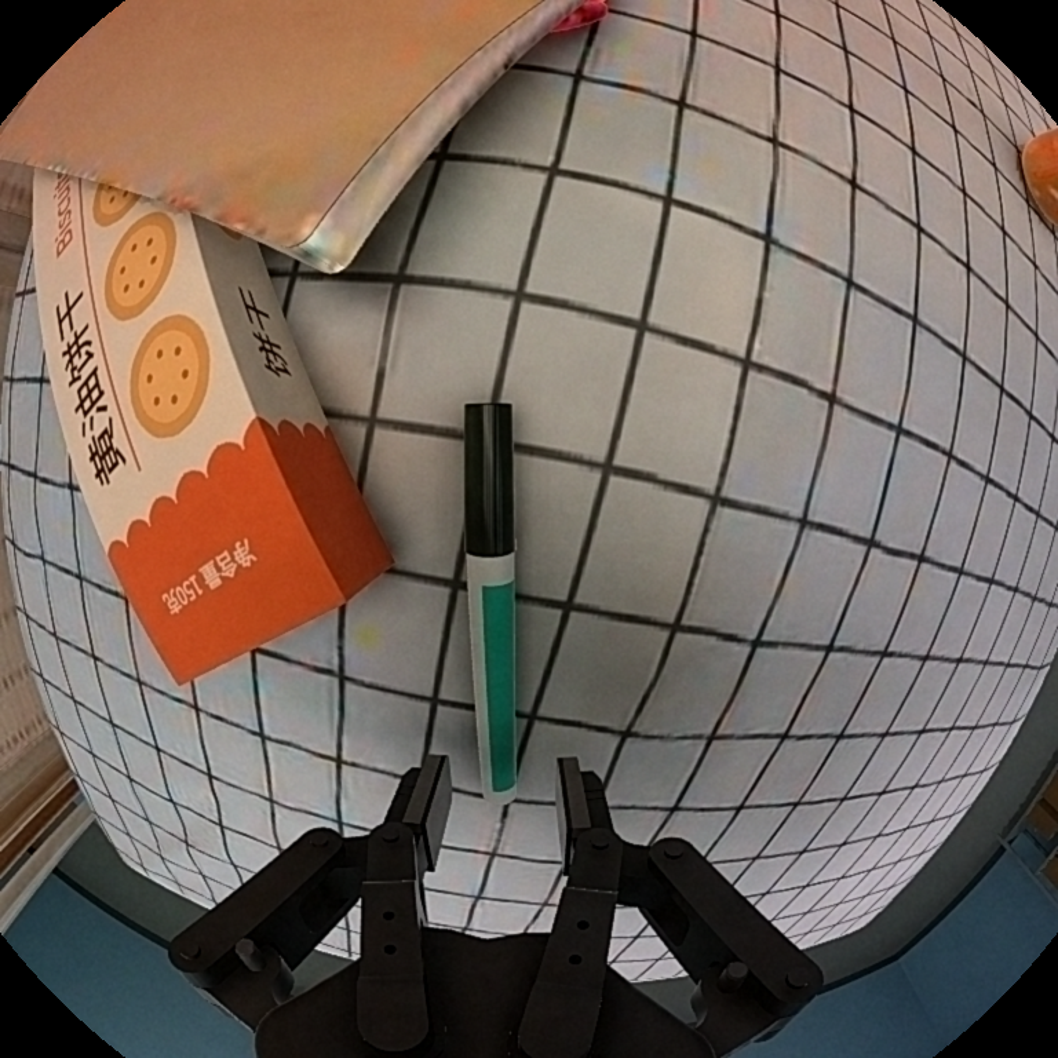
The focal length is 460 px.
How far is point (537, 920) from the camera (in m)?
0.20
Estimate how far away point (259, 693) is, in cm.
16.0
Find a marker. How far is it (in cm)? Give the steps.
Location: (486, 577)
Edges: (474, 680), (515, 678)
Size in pixels = √((515 - 474)² + (680 - 678)²) = 41 px
Physical size ≈ 1.3 cm
Distance = focal length × physical size / size in pixels = 460 × 1.3 / 41 = 14.6 cm
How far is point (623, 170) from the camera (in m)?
0.12
